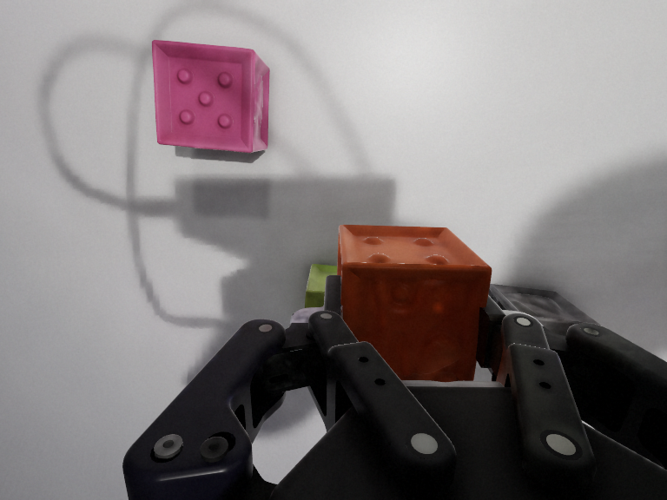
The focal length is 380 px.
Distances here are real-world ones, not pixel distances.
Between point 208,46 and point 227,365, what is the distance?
0.571ft

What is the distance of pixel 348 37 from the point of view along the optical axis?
243mm

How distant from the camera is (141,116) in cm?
26.1

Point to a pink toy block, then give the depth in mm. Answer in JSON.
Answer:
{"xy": [213, 99], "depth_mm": 210}

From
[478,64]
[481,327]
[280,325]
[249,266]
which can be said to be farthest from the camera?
[249,266]

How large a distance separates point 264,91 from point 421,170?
0.392 ft

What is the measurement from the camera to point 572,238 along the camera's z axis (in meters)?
0.281

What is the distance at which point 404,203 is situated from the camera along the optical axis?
27.5 cm

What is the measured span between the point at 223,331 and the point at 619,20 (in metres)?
0.350

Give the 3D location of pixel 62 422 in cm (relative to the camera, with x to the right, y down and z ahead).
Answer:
(-24.5, 15.6, 34.2)

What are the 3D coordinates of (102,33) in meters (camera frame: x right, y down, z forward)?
(-0.150, -0.141, 0.246)

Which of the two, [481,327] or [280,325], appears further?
[481,327]

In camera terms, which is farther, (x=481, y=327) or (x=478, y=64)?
(x=478, y=64)

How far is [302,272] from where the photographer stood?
293 mm

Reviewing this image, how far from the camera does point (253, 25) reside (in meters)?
0.243

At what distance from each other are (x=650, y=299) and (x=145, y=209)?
15.47 inches

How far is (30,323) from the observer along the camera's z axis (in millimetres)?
312

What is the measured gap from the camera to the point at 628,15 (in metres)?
0.236
